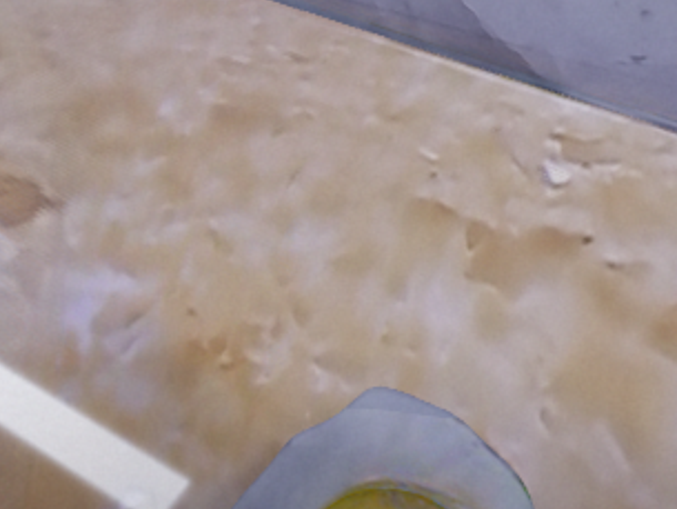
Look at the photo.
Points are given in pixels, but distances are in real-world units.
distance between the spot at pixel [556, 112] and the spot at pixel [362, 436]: 26.0 cm
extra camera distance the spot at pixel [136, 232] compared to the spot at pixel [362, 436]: 13.5 cm
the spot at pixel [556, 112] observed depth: 31.0 cm
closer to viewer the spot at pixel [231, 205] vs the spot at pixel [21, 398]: The spot at pixel [21, 398]
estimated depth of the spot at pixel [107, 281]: 24.5 cm
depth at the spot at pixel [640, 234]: 23.5 cm
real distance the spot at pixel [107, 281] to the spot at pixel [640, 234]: 24.7 cm
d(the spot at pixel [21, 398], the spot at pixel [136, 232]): 8.6 cm
